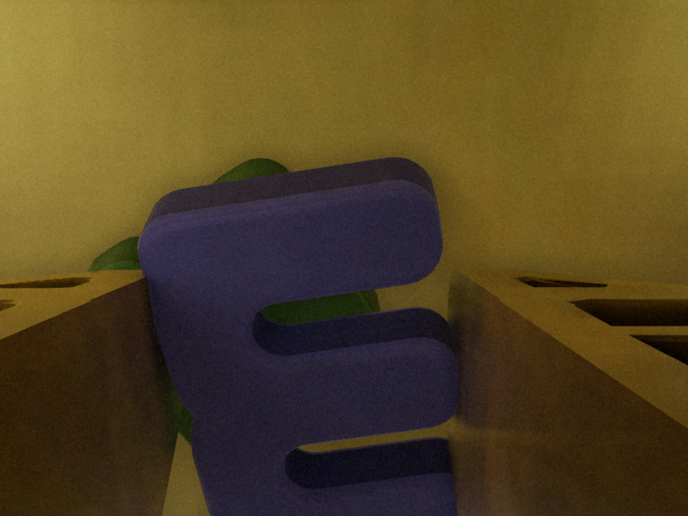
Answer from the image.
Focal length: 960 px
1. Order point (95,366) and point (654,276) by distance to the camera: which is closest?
Point (95,366)
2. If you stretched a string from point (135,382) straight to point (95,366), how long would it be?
1.0 cm
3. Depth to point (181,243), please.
7.2 cm
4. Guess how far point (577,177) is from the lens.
8.4 cm
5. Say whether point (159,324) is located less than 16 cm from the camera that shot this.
Yes
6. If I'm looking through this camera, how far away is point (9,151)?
8.5 cm
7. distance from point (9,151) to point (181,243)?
2.3 cm
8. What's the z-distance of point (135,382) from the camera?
7.1 cm
